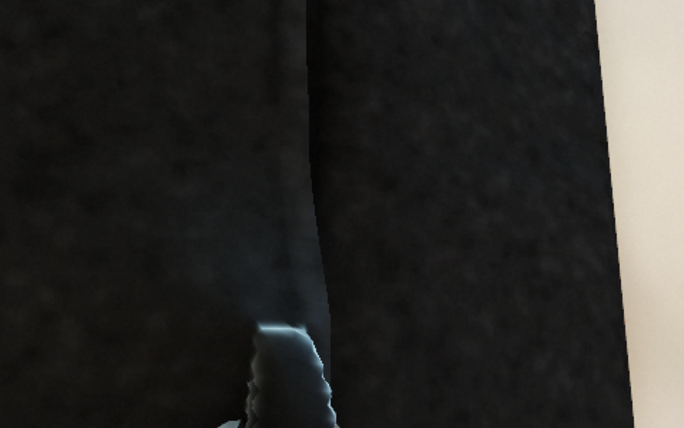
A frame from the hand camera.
How far does the camera sit from the surface at <377, 193> in millimetres?
Answer:
162
How far does the camera sit from the surface at <191, 311> in millimetres?
Answer:
124
How far does the camera sit from the surface at <178, 169> in millimetres?
Answer:
136
How far does the camera sit from the surface at <305, 427> in millimetres?
Answer:
104
